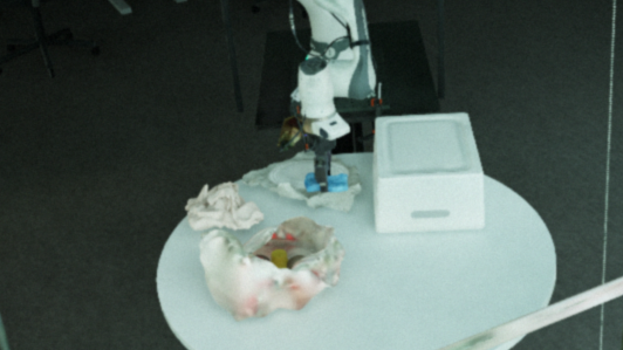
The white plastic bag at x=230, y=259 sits two hundred nine centimetres from the camera.
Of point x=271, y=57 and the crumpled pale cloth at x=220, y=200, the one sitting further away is point x=271, y=57.
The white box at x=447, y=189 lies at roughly two hundred thirty-one centimetres from the camera.
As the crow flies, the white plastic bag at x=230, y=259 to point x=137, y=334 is one hundred thirty-three centimetres.
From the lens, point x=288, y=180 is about two hundred fifty-five centimetres away.
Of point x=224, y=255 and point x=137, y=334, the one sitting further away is point x=137, y=334.
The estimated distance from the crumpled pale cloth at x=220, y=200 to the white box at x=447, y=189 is sixty-one centimetres.
